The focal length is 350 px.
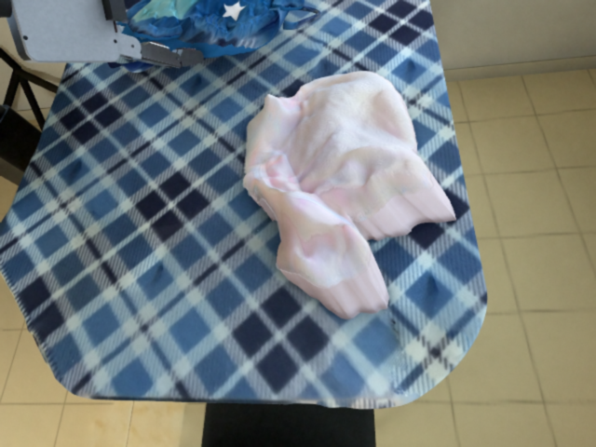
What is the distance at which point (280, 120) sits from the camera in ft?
2.01

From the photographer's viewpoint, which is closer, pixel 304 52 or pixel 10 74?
pixel 304 52

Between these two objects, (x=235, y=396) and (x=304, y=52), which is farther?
(x=304, y=52)

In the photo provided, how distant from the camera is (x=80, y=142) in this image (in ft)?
2.33

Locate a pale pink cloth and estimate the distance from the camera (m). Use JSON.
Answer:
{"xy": [367, 177], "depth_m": 0.517}

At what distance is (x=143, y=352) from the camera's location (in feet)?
1.69

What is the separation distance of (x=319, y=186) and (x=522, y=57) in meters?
1.67

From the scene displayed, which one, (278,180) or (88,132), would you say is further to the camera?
(88,132)

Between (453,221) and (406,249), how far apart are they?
8.6 cm

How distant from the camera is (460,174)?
0.56m

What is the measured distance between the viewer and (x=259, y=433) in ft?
2.71

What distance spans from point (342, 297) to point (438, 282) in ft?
0.46

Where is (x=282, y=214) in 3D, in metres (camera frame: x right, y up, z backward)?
(-0.022, 0.013, -0.506)

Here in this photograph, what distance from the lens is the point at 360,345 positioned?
0.47 meters

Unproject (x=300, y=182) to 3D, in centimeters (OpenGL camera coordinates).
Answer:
(0.4, 6.5, -54.5)

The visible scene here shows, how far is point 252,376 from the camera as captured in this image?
478 millimetres

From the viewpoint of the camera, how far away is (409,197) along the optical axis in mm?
505

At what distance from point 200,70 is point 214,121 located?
152 mm
